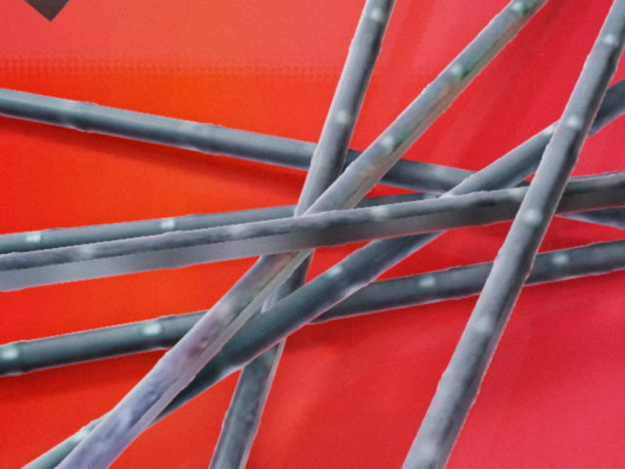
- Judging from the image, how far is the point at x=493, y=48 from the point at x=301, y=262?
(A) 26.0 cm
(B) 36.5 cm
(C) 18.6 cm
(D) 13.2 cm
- D
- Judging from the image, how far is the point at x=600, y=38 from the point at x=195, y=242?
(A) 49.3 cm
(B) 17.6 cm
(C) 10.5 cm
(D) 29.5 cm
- B
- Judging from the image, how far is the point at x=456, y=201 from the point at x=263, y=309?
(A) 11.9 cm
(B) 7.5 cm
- B
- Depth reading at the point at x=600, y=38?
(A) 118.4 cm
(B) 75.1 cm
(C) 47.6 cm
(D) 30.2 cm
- C
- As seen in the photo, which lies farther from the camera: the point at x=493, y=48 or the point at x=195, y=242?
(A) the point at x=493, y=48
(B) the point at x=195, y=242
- A
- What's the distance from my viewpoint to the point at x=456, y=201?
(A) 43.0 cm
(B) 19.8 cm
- A
